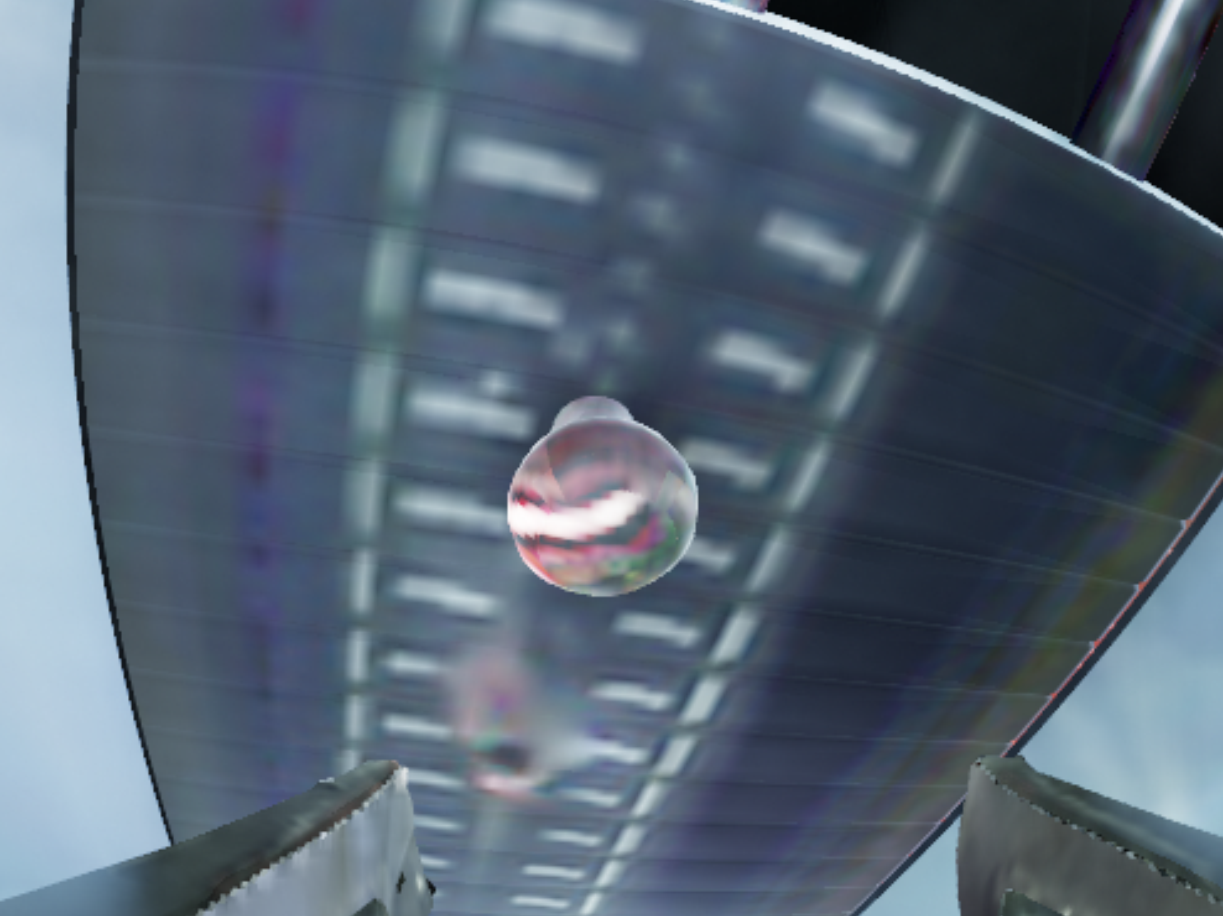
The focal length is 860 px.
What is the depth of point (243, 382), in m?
0.128
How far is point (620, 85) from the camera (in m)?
0.106
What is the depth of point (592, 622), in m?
0.176
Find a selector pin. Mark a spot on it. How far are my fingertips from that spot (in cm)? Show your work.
Where the fingertips would meet: pixel (691, 824), depth ≈ 7.9 cm
Selector pin: pixel (630, 523), depth ≈ 11.9 cm
Forward = object depth - fingertip depth = 11.9 - 7.9 = 4.0 cm
Right of the fingertips ≈ -0.7 cm
Down from the fingertips ≈ -3.1 cm
Distance = √(forward² + right² + down²) = √(4.0² + (-0.7)² + (-3.1)²) = 5.1 cm
